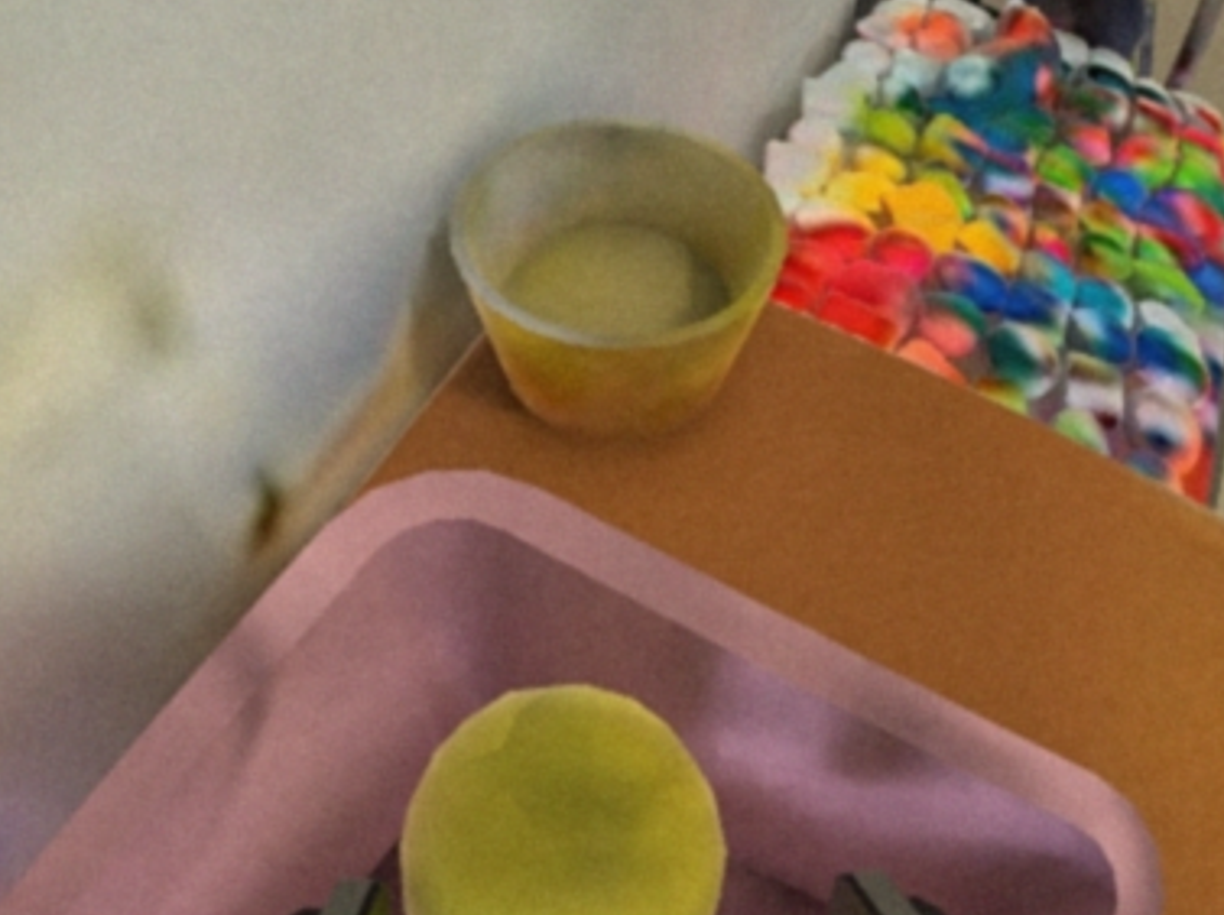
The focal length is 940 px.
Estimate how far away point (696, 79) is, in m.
0.407
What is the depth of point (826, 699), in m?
0.142
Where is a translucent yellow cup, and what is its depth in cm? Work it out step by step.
Position in the image: (599, 235)
Endpoints: (568, 121), (697, 412)
Span in pixels = sqrt((697 - 568)^2 + (412 - 121)^2) = 318 px
True span ≈ 9.6 cm
Depth = focal length * true span / span in pixels = 940 * 9.6 / 318 = 28.4 cm
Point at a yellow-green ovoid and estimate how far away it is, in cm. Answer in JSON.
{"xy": [560, 848], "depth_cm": 10.1}
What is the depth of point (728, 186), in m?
0.268
